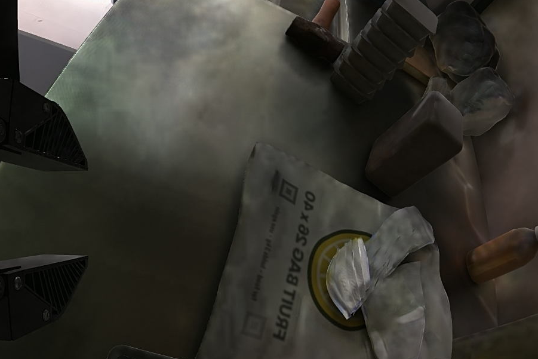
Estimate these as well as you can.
Measure how far the hammer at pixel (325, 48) is from the gripper's fingertips. (Unit: mm) Leave out the unit.
Answer:
422
Can you tell me the distance from the gripper's fingers to the spot at pixel (67, 196) in mm? Leave out the unit.
Answer:
113
Where is the spot at pixel (154, 138) vertically relative to where my hand is pointing, in the wrist camera image in mm? Leave out the unit. Use signs: + is down.
Answer:
-75
Which way, and how far, should the hand shift sideways to be centered on the spot at pixel (154, 138) in mm? Leave out the unit. Use signs: + is right.
Answer:
7
Is 400 millimeters more than the distance from the fingertips to the spot at pixel (102, 70)? Reply YES or NO.
Answer:
YES.
